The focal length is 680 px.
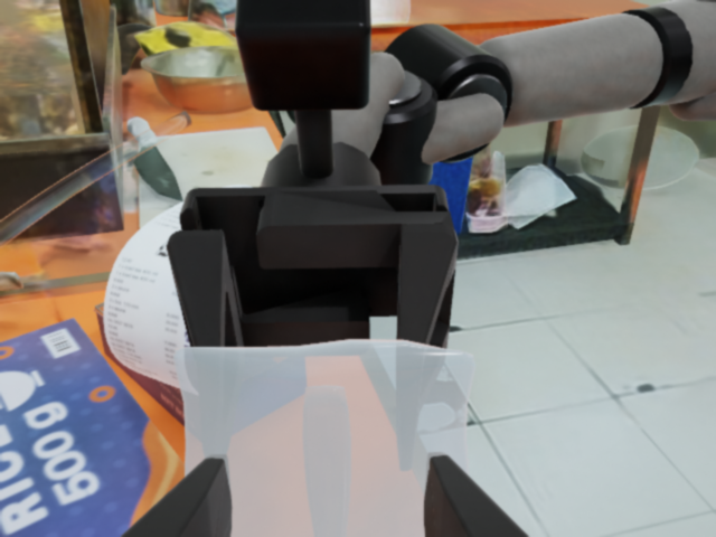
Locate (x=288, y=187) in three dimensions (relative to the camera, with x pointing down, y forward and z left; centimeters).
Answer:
(-3.1, 26.3, 2.7)

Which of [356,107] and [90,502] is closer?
[356,107]

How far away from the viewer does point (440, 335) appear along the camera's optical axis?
263 millimetres

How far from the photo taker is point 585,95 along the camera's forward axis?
1.351ft

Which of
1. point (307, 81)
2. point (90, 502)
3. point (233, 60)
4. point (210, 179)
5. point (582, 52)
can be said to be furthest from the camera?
point (233, 60)

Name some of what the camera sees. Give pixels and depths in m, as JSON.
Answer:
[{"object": "steel bowl", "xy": [200, 82], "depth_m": 1.223}, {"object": "kitchen knife", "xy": [143, 163], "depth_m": 1.006}]

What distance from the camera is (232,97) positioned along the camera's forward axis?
1.260 meters

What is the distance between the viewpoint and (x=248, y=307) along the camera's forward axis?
29.6cm

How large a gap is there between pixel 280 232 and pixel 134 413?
146mm

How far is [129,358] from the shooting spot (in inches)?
19.85

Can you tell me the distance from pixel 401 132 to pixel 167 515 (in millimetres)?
263

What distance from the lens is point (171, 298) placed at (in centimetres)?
45.6

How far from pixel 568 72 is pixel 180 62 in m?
1.139

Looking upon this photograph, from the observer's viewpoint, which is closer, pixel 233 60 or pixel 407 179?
pixel 407 179

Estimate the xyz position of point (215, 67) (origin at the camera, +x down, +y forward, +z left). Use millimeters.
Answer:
(-417, 1415, 296)

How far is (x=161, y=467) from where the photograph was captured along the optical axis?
0.302 meters

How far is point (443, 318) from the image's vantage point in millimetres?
265

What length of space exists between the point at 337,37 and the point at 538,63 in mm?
219
